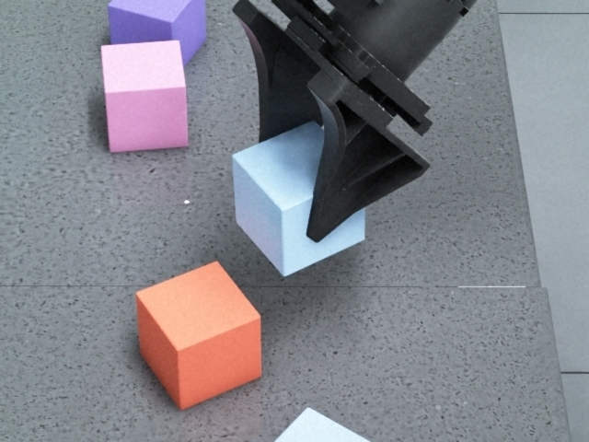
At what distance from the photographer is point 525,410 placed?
1.007 meters

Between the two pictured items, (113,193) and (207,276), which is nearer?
(207,276)

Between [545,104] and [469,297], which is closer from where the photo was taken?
[469,297]

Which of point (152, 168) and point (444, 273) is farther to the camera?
point (152, 168)

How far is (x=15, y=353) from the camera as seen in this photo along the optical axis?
3.407ft

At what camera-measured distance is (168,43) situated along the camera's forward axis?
1.182m

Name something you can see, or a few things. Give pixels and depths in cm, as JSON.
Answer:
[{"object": "pink block", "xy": [151, 122], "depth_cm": 116.5}, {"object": "orange block", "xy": [175, 316], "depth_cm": 98.8}]

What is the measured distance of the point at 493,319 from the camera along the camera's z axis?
3.484 ft

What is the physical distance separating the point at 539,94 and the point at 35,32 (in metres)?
1.462

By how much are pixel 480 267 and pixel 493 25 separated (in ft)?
0.884

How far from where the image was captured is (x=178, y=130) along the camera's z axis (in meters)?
1.172

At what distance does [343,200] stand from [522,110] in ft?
5.507

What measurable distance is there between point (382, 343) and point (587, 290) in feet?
4.288

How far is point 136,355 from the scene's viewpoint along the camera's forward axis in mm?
1037

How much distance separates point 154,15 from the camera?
121.2 centimetres

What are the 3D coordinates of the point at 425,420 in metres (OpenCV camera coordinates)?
(0.078, 0.118, 1.000)

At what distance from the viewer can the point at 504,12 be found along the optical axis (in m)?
2.787

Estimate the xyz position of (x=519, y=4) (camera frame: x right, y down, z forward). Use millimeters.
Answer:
(374, -360, 2804)
